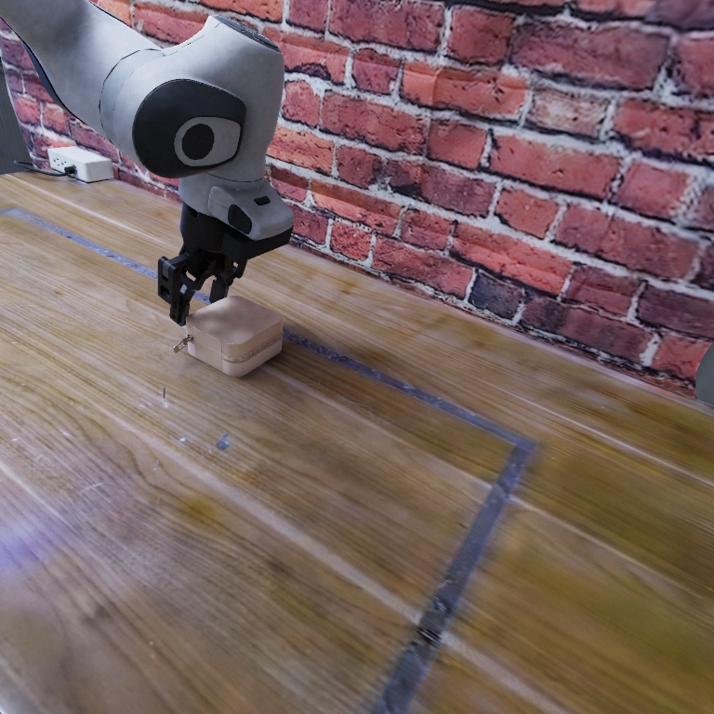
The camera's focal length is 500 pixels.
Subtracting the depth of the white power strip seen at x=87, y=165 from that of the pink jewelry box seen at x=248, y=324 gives -498 mm.
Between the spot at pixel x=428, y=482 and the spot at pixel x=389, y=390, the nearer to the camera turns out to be the spot at pixel x=428, y=482.
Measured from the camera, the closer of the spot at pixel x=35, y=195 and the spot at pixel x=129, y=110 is the spot at pixel x=129, y=110.
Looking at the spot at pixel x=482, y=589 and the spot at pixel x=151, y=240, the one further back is the spot at pixel x=151, y=240.
